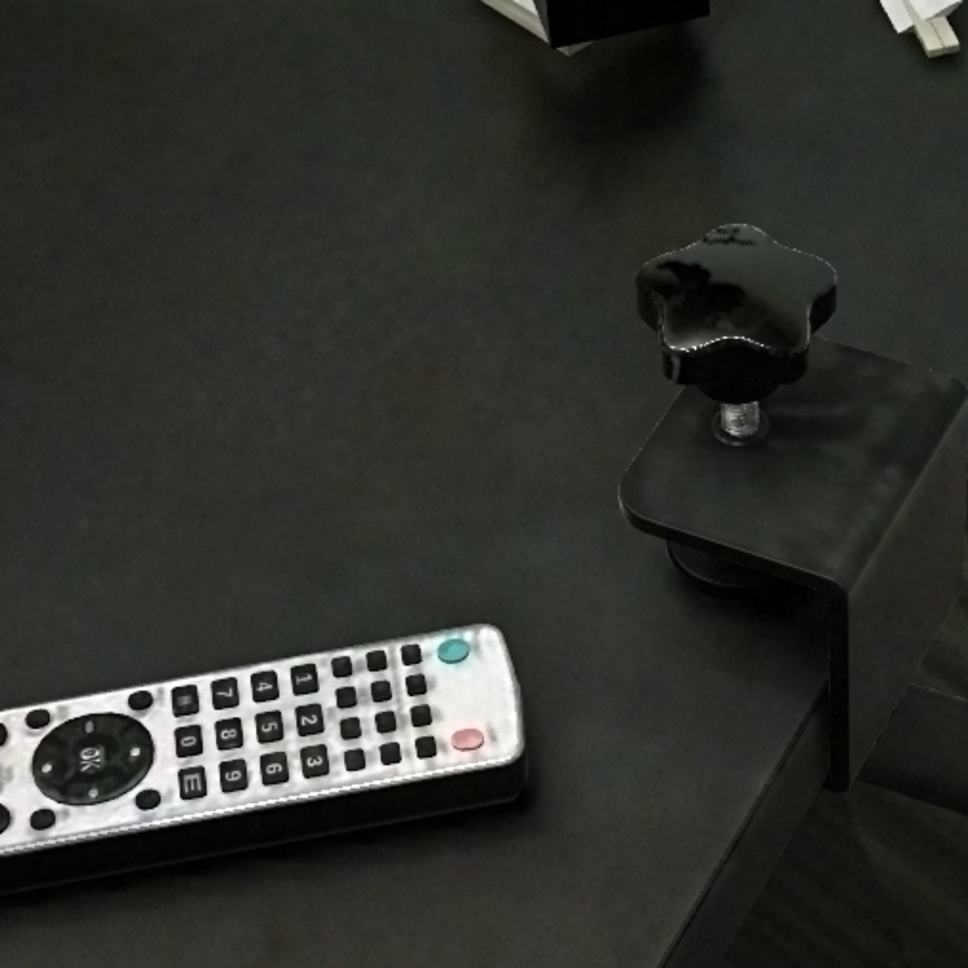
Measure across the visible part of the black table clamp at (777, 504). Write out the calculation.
True size ≈ 8.7 cm
Endpoints: (679, 576), (952, 377)
Size in pixels = sqrt((952 - 679)^2 + (576 - 377)^2) = 338 px
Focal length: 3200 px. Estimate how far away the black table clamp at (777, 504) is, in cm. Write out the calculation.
Depth = focal length * true size / size in pixels = 3200 * 8.7 / 338 = 82.4 cm
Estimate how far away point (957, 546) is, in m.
0.856
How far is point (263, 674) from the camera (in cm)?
78.9
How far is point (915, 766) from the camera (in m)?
1.792
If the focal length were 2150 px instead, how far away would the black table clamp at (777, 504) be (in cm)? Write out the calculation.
Depth = focal length * true size / size in pixels = 2150 * 8.7 / 338 = 55.3 cm
